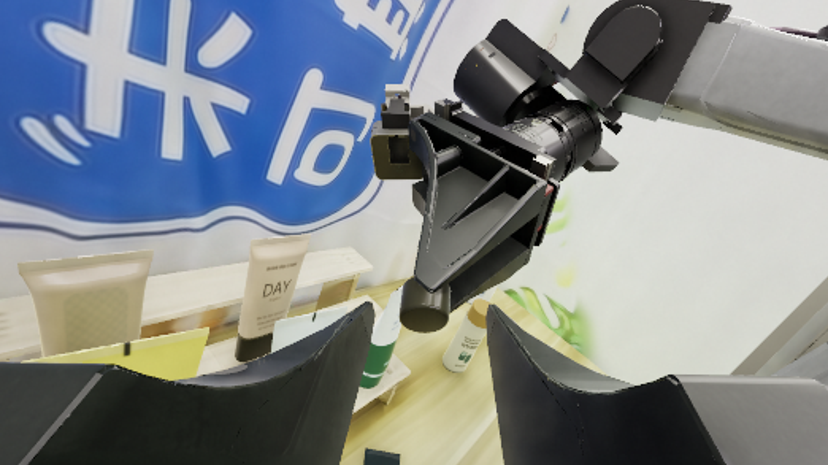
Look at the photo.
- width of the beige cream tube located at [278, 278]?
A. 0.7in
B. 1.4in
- B
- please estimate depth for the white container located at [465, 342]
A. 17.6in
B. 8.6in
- A
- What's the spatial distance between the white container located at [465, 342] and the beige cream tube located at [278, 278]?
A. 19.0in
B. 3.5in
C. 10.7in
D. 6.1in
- C
